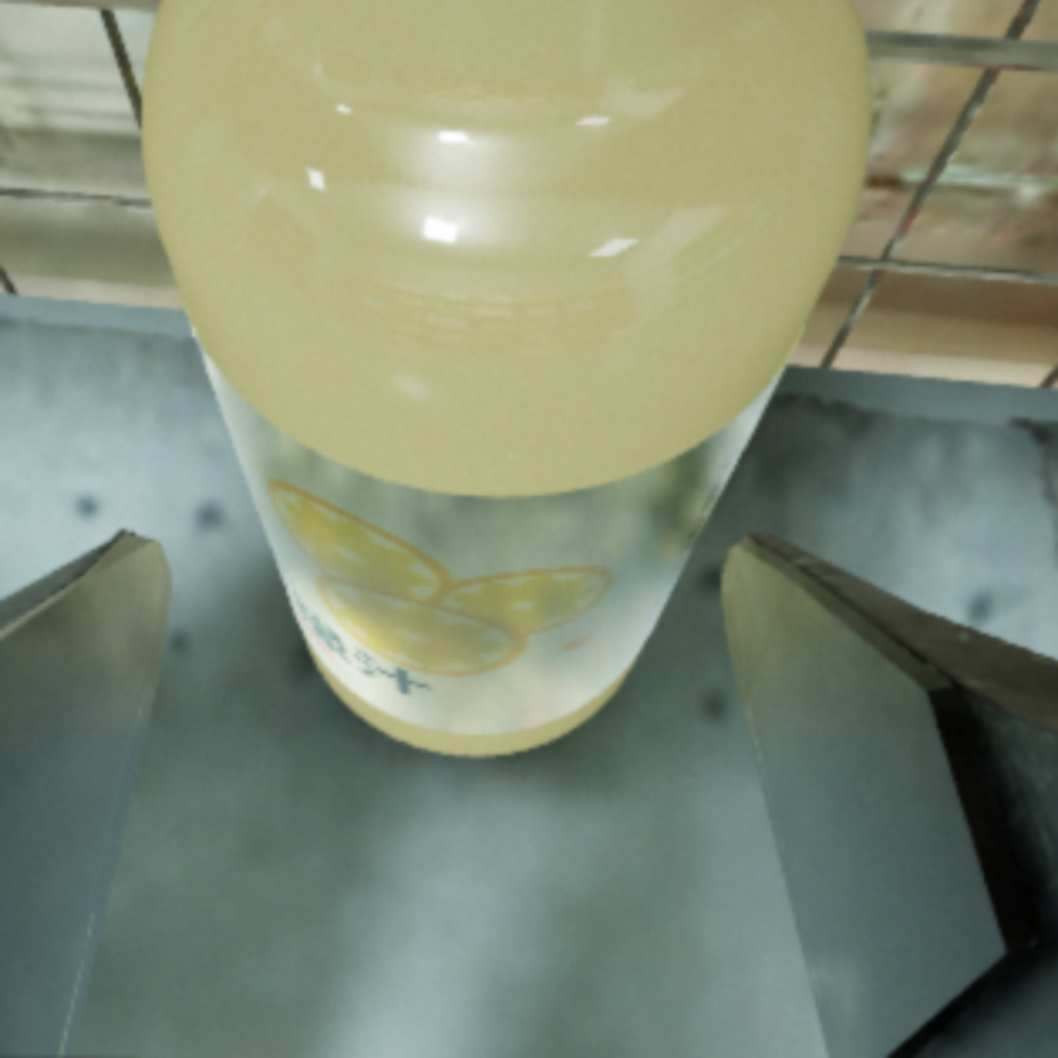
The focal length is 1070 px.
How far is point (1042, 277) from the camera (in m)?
0.224
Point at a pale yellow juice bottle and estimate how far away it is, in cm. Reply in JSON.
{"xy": [537, 65], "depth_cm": 6.8}
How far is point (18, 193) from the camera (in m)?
0.242
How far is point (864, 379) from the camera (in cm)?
22.5
